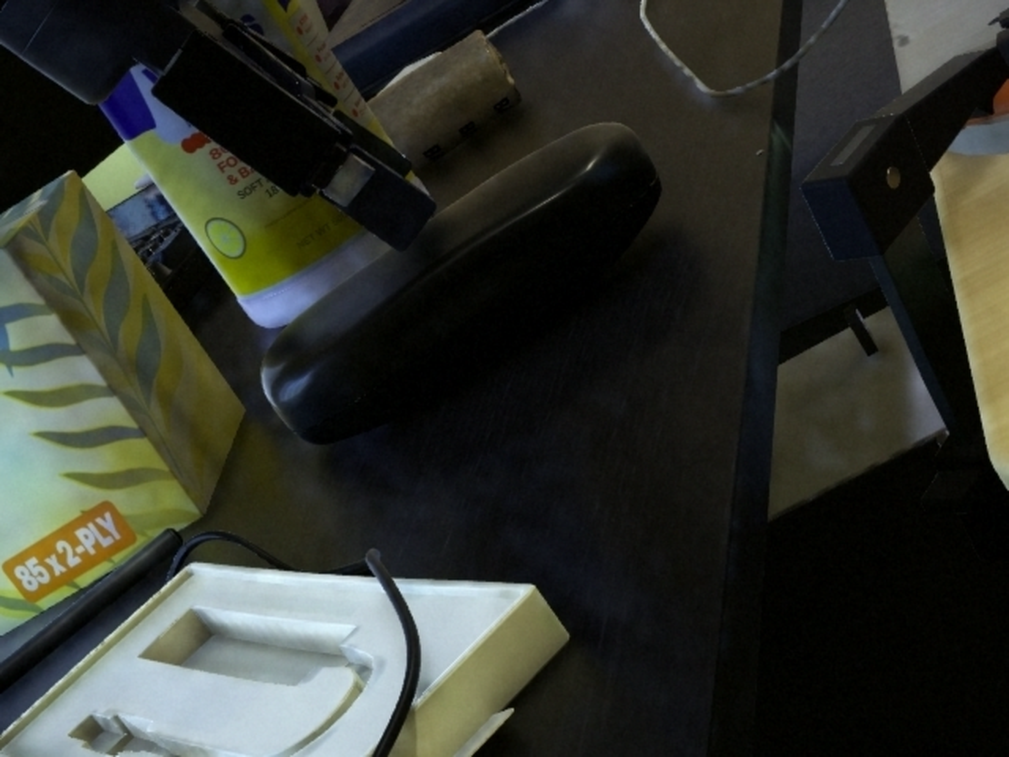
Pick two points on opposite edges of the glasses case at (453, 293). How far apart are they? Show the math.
Physical size ≈ 16.5 cm
Edges: (280, 416), (649, 156)
Size in pixels = √((649 - 280)² + (416 - 156)²) = 451 px
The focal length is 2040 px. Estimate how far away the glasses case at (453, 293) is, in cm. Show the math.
Depth = focal length × physical size / size in pixels = 2040 × 16.5 / 451 = 74.6 cm
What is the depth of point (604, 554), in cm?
54.4
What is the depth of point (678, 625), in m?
0.48
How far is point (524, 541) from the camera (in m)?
0.58
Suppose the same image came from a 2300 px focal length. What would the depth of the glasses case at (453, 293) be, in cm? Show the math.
Depth = focal length × physical size / size in pixels = 2300 × 16.5 / 451 = 84.1 cm
